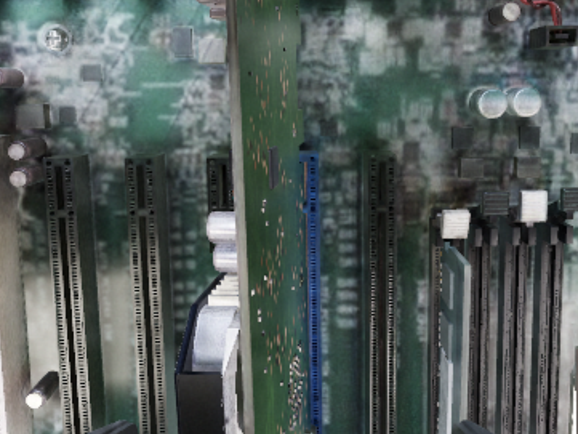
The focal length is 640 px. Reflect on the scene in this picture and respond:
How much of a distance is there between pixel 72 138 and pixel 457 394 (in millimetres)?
120

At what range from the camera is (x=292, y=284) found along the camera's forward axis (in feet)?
0.49

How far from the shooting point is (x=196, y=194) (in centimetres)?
17.7

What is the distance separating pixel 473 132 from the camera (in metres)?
0.17

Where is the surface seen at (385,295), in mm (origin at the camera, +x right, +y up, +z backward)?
(26, -21, -169)

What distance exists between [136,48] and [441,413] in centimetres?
12.6

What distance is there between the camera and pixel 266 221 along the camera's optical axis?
0.396 ft

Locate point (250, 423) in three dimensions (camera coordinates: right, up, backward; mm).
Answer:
(-6, -35, -113)

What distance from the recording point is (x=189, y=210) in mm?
178

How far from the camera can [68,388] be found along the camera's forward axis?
0.17 m

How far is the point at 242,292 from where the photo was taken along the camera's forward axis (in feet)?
0.35

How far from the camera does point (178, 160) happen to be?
176 millimetres

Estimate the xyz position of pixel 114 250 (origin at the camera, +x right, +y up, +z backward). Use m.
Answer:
(-0.048, -0.009, -0.181)

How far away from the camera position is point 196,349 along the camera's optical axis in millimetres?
121
